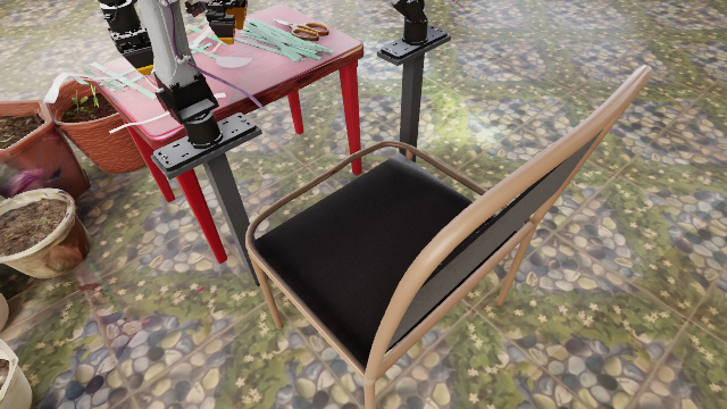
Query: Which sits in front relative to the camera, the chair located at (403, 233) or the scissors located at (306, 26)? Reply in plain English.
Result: The chair is nearer the lens.
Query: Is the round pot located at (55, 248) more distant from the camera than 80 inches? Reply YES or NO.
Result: NO
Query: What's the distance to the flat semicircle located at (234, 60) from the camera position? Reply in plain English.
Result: I'd estimate 43.6 inches.
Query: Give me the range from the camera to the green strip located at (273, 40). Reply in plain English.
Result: 46.0 inches.
